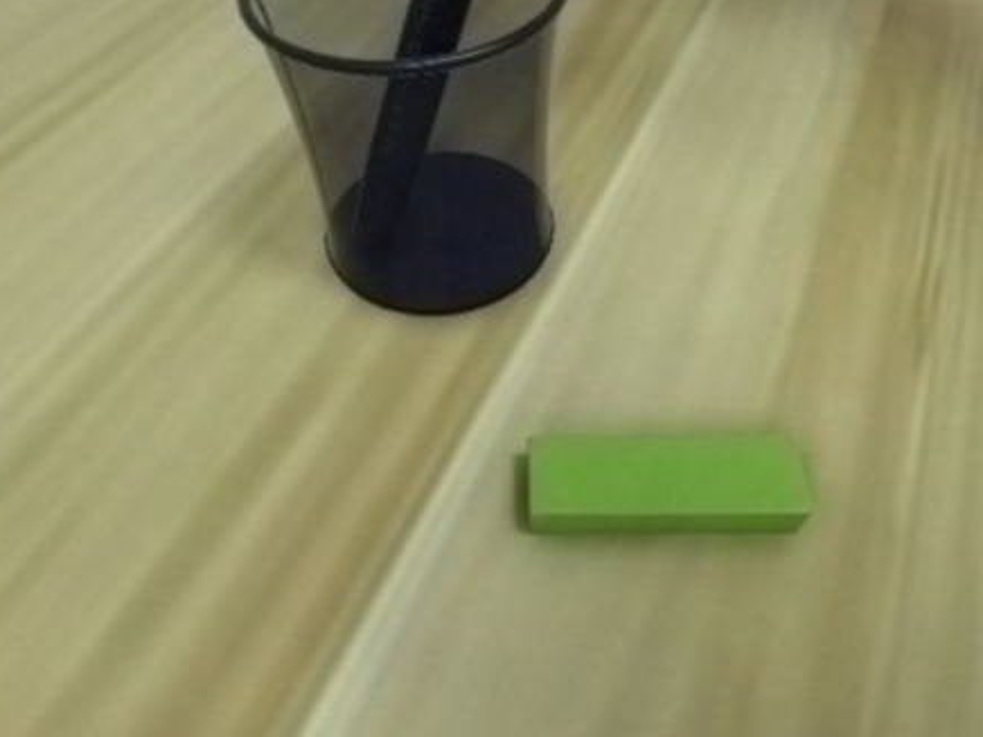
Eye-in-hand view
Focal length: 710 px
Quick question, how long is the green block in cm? 7.3 cm
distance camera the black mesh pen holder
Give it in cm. 21.1 cm
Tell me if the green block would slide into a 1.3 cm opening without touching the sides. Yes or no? No
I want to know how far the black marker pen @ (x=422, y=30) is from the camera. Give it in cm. 20.7 cm
